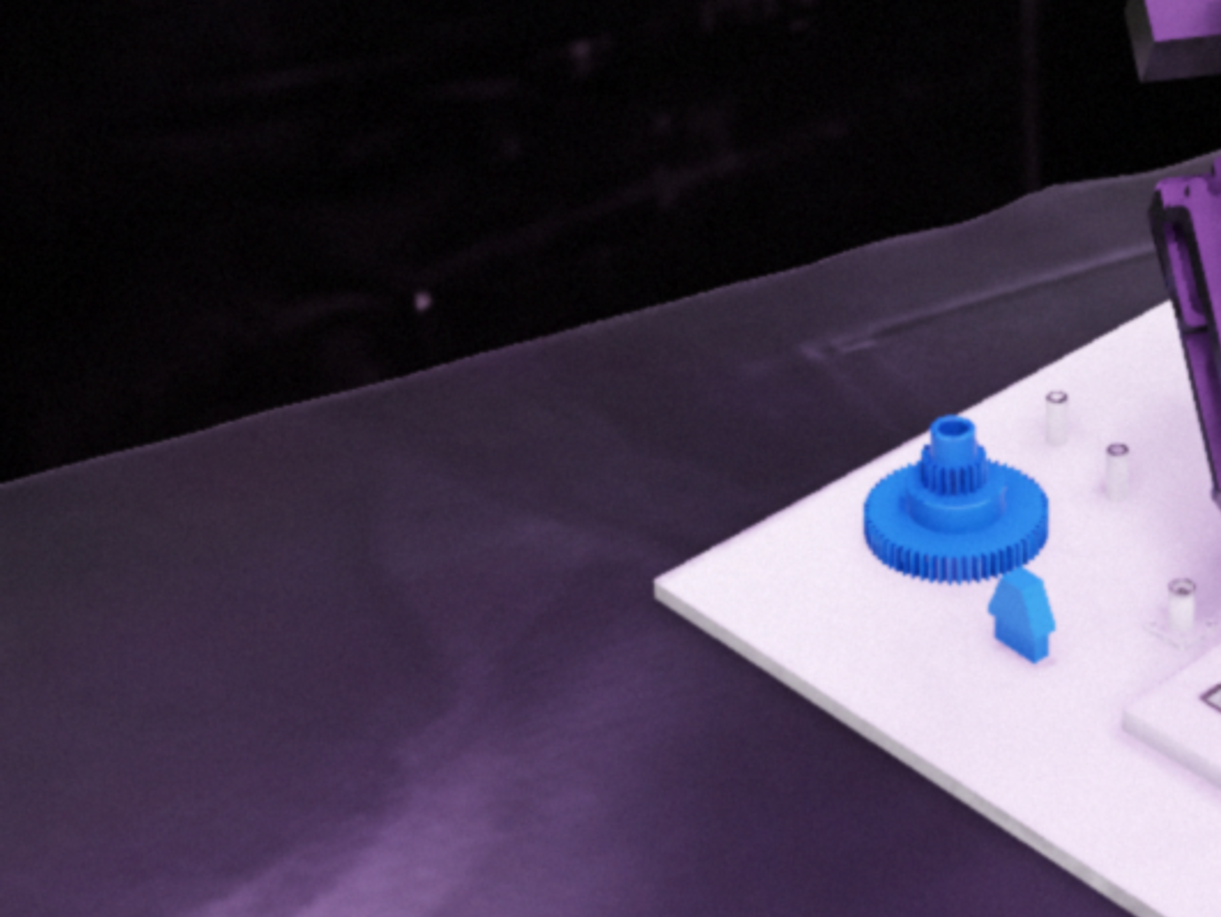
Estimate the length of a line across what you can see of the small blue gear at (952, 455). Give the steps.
Actual size ≈ 2.6 cm
Opposite edges: (952, 415), (952, 494)
Size in pixels = 494 − 415 = 79 px
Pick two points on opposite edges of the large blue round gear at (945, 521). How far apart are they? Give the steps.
Actual size ≈ 6.1 cm
Opposite edges: (864, 521), (1048, 521)
Size in pixels = 1048 − 864 = 184 px
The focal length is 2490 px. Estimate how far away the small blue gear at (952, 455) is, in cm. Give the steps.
Distance = focal length × actual size / size in pixels = 2490 × 2.6 / 79 = 81.9 cm
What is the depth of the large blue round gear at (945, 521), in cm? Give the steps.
Distance = focal length × actual size / size in pixels = 2490 × 6.1 / 184 = 82.5 cm
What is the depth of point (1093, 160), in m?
1.689
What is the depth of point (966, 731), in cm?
74.9
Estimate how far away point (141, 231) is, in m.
1.266
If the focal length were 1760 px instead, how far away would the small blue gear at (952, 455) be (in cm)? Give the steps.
Distance = focal length × actual size / size in pixels = 1760 × 2.6 / 79 = 57.9 cm
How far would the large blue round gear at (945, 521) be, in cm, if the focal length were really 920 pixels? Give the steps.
Distance = focal length × actual size / size in pixels = 920 × 6.1 / 184 = 30.5 cm
